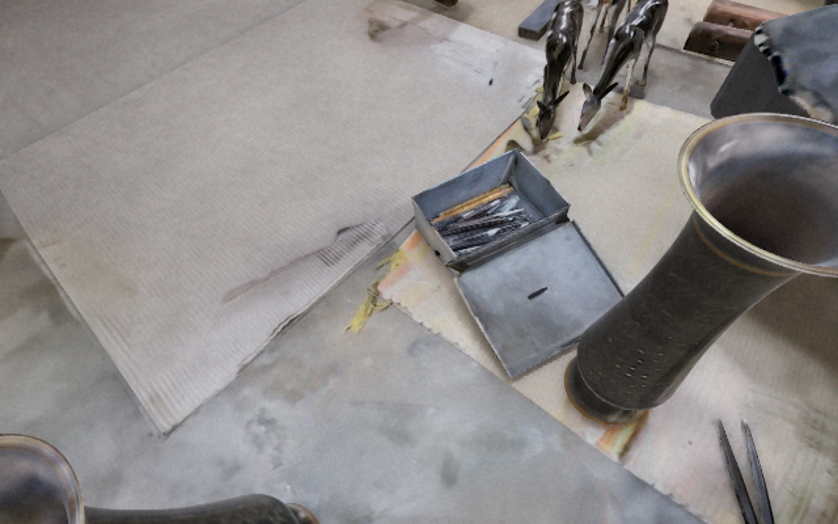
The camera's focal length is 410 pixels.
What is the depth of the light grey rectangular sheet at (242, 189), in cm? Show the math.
True span ≈ 93.3 cm
Endpoints: (74, 304), (479, 28)
Span in pixels = √((479 - 74)² + (304 - 28)²) = 490 px
Depth = focal length · true span / span in pixels = 410 · 93.3 / 490 = 78.1 cm
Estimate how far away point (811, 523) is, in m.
0.40
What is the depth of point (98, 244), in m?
0.68
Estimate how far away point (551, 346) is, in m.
0.51
